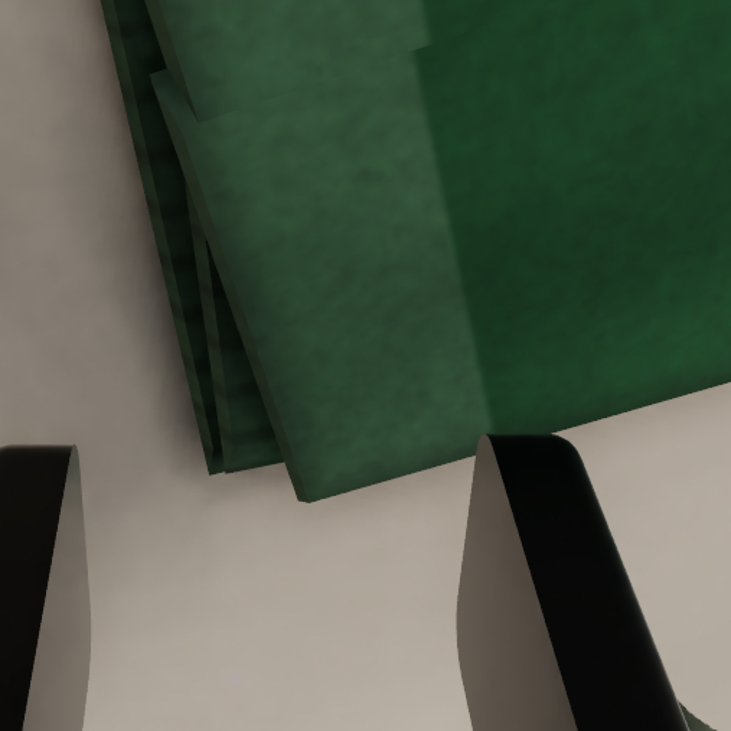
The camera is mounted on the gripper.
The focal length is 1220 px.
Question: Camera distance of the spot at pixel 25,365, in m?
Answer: 0.140 meters

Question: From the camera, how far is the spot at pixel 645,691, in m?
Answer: 0.068 meters

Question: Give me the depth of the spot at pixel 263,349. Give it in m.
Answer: 0.131 meters

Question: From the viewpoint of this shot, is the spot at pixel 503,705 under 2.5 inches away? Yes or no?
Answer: No

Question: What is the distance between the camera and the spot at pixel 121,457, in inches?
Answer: 6.0 inches

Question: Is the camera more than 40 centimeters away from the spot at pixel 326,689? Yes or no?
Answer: No

